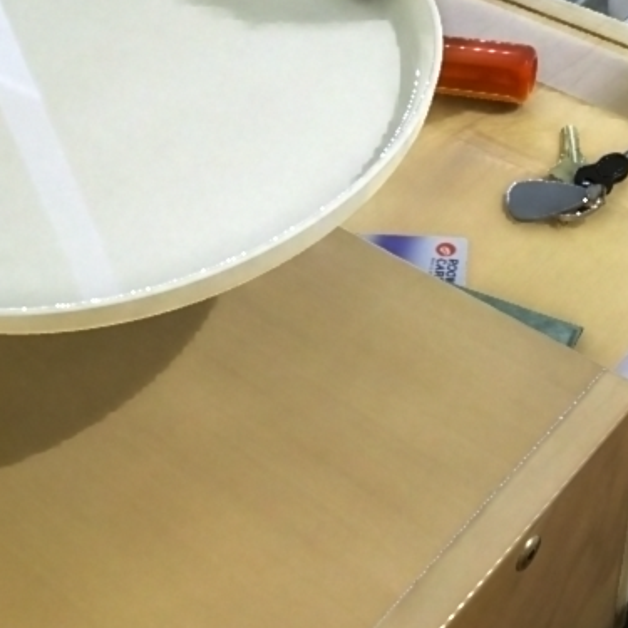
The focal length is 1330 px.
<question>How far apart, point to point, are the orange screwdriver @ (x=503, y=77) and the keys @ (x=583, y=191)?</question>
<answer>8.2 cm</answer>
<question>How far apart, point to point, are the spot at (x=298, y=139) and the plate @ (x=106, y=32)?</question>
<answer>11.8 cm</answer>
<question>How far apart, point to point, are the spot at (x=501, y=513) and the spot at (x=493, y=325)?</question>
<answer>9.3 cm</answer>
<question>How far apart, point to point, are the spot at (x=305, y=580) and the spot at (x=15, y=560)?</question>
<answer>10.3 cm</answer>
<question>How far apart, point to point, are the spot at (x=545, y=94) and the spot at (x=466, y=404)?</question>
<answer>24.5 cm</answer>
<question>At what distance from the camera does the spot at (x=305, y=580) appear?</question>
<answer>46.6 cm</answer>
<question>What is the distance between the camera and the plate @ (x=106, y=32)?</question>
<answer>55.0 cm</answer>
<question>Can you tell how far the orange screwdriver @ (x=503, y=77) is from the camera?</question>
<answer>67.5 cm</answer>
